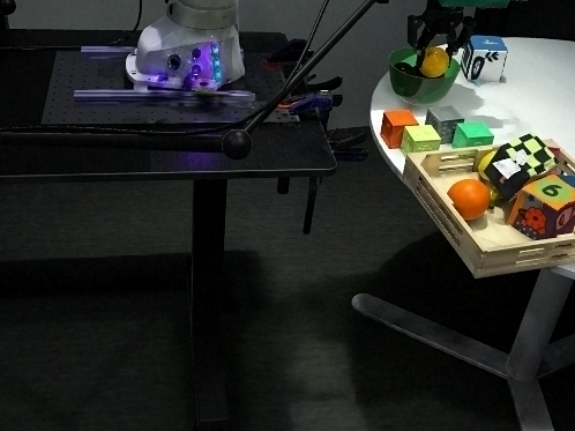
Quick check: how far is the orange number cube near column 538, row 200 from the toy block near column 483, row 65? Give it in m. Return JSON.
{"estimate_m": 0.59}
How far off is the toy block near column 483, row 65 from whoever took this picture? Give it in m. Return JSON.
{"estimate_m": 1.66}
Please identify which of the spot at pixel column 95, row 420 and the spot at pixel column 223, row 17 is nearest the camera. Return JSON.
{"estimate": "spot at pixel column 223, row 17"}
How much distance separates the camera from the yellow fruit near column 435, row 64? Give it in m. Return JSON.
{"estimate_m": 1.48}
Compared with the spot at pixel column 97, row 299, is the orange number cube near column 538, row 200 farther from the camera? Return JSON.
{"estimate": false}
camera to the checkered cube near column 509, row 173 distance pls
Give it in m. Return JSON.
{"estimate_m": 1.19}
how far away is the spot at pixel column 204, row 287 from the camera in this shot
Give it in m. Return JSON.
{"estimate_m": 1.74}
